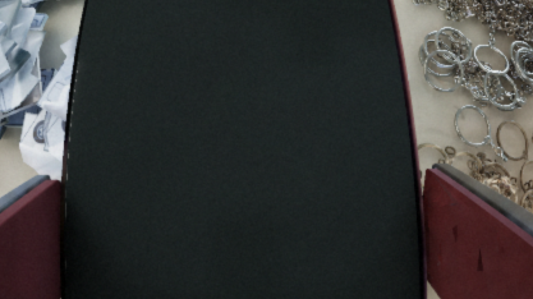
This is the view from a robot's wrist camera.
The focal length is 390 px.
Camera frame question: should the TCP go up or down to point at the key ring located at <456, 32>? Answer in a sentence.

It has to go up to point at the key ring located at <456, 32>.

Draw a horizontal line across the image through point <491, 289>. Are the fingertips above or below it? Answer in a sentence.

In the image, the fingertips are above point <491, 289>.

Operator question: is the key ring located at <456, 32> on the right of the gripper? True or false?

true

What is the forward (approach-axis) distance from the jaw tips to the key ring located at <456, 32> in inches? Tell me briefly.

6.1 in in the pointing direction.

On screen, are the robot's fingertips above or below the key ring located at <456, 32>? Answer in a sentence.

The robot's fingertips appear below the key ring located at <456, 32> in the image.

